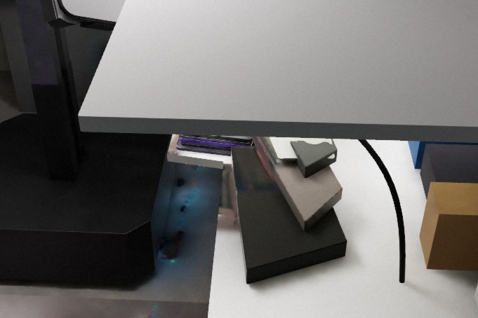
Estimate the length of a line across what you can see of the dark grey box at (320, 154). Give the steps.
True size ≈ 8.4 cm
Opposite edges: (293, 160), (337, 151)
Size in pixels = √((337 - 293)² + (160 - 151)²) = 45 px
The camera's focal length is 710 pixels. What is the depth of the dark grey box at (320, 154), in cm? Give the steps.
Depth = focal length · true size / size in pixels = 710 · 8.4 / 45 = 132.5 cm
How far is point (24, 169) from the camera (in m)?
2.280
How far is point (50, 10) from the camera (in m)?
1.515
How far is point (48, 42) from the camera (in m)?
1.943
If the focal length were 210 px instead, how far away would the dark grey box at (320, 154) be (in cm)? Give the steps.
Depth = focal length · true size / size in pixels = 210 · 8.4 / 45 = 39.2 cm
